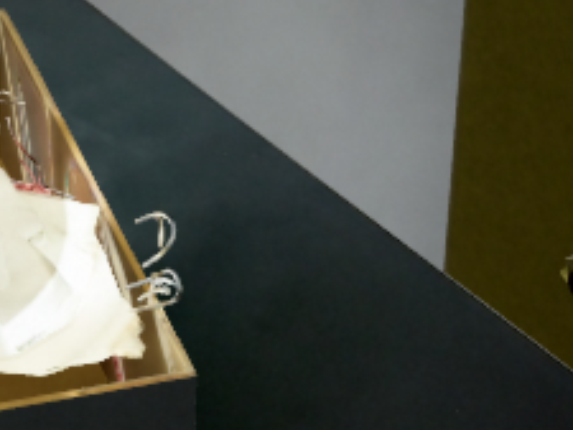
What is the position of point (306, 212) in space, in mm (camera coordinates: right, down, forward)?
(5, -1, 999)

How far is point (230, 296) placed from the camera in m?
0.968

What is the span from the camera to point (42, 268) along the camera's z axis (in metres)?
0.886

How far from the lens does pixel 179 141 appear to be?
3.358 ft

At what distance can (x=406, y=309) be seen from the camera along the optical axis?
0.967m

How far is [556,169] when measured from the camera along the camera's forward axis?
125.3cm

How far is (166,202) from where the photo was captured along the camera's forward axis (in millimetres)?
1000

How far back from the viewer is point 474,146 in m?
1.286

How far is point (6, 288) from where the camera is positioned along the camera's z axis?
0.879m

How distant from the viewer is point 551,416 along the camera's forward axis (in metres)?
0.934
